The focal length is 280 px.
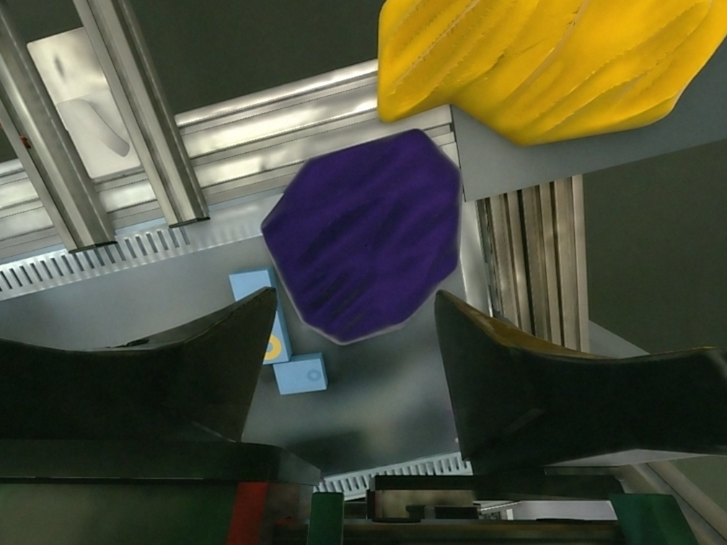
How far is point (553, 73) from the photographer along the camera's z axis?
239mm

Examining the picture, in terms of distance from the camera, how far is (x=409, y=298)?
0.318 m

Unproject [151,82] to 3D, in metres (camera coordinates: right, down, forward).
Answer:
(-0.194, -0.175, 0.260)

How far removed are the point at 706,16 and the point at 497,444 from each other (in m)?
0.372

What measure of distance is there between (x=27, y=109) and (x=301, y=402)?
39.0 centimetres

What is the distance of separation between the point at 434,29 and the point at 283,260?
24.9 cm

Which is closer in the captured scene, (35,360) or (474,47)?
(35,360)

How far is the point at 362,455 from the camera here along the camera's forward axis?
387mm

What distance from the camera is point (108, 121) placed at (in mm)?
266

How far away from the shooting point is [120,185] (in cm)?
29.5

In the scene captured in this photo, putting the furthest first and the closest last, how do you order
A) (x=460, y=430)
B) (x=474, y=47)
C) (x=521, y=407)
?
(x=474, y=47) → (x=460, y=430) → (x=521, y=407)

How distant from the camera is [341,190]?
0.285m

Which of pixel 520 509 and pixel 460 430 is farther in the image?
pixel 520 509

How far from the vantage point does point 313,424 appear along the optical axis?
373 millimetres

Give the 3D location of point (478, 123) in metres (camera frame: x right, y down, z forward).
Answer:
(0.112, -0.145, 0.272)

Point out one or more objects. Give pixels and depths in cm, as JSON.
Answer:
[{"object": "pale blue box", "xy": [301, 374], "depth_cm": 33.6}]

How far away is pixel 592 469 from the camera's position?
70 mm

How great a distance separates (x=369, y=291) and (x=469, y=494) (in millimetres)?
252
